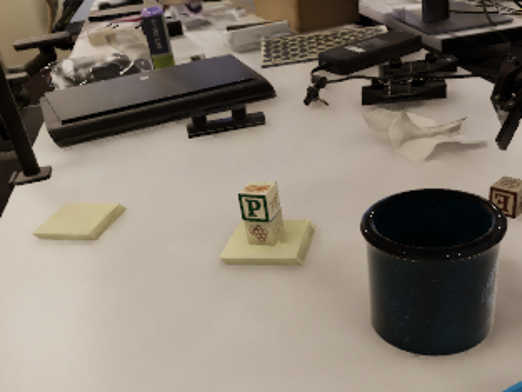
Which sits further from the lens, the black laptop or the wooden block at (259, 209)?
black laptop
What distance separates the dark mug at (434, 231) from the camera? Measure in centimeters. Just the number.
49.1
Can you tell how far the screen at (427, 19) is from the camera? Measure in centimeters. Just the number.
136.4
Give the depth of the black power adapter at (344, 64) relative to the camera. Measure in centimeters. Just the number.
112.1
